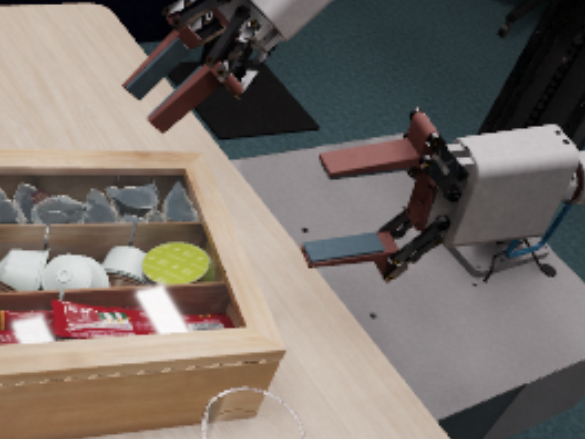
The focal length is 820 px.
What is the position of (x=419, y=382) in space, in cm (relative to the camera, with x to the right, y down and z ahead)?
(17.4, 22.4, 111.8)

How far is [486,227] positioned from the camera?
24.23 inches

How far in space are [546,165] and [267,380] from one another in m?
0.254

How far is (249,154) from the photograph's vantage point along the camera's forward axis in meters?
2.080

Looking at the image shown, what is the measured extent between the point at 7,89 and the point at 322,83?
5.456ft

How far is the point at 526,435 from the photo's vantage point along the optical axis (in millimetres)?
1638

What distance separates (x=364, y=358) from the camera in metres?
0.727

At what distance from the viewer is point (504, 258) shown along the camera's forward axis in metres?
1.368

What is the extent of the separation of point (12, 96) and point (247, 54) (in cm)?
32.9

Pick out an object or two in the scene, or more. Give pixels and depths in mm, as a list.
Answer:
- light wooden tea box [58, 331]: 550 mm
- clear plastic cup [247, 417]: 558 mm

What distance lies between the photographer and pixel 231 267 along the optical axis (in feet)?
2.092

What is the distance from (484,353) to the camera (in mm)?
1201

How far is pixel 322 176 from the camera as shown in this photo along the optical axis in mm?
1417

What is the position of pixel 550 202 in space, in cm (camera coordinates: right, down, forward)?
(19.1, -1.2, 61.8)
